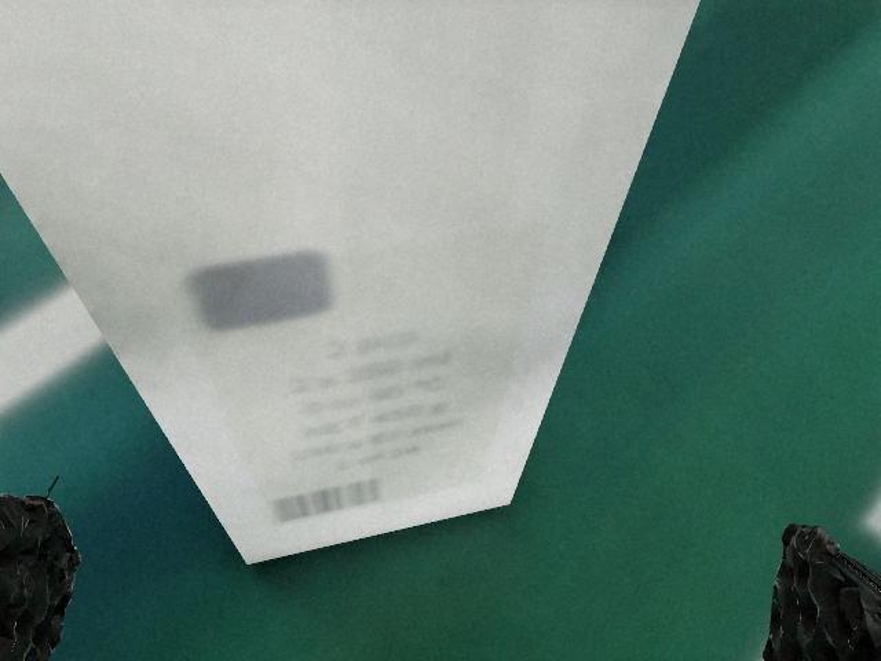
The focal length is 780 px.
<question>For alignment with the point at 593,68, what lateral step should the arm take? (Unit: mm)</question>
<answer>Right 22mm.</answer>
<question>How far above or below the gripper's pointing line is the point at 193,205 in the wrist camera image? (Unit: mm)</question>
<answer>Up 36mm.</answer>
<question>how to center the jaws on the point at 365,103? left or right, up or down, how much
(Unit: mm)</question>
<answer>Left 7mm; up 50mm.</answer>
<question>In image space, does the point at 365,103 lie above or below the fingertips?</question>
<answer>Above.</answer>
